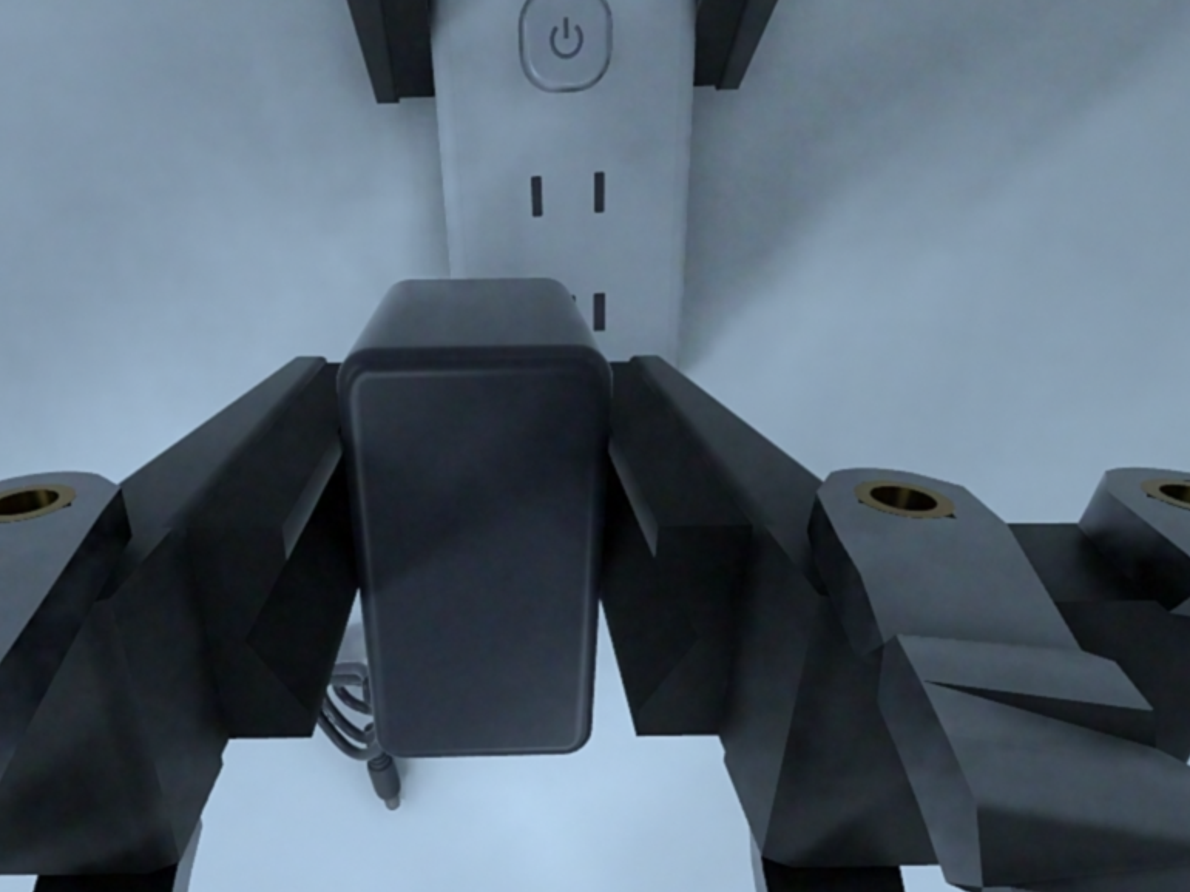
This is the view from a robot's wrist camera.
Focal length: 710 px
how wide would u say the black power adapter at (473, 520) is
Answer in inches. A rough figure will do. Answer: 1 in
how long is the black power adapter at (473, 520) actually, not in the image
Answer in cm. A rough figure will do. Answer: 6 cm
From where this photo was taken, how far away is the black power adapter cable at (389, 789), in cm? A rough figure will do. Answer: 24 cm
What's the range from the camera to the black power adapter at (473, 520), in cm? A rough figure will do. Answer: 8 cm
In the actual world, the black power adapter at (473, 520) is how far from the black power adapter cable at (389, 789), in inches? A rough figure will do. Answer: 8 in
